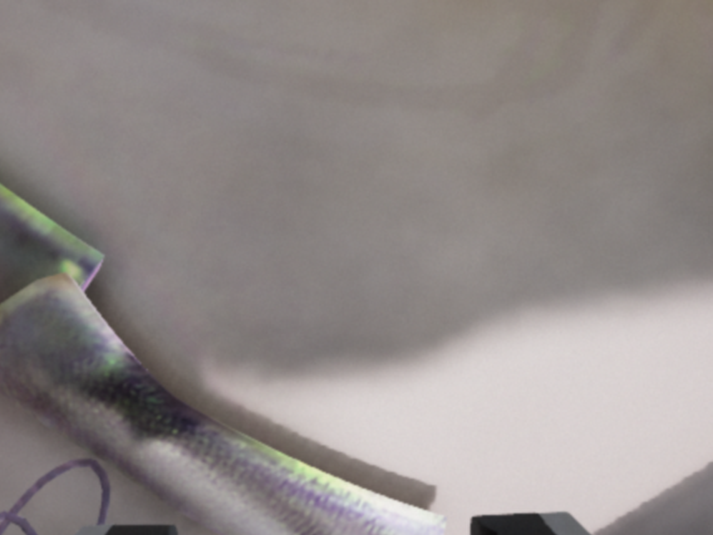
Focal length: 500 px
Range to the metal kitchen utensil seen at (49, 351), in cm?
9 centimeters or so.
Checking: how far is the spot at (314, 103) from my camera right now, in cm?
The depth is 10 centimeters.
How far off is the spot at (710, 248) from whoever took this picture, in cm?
15 centimeters from the camera.
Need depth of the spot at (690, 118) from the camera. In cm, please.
It's 13 centimeters away.
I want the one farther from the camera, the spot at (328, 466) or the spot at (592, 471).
The more distant is the spot at (592, 471).
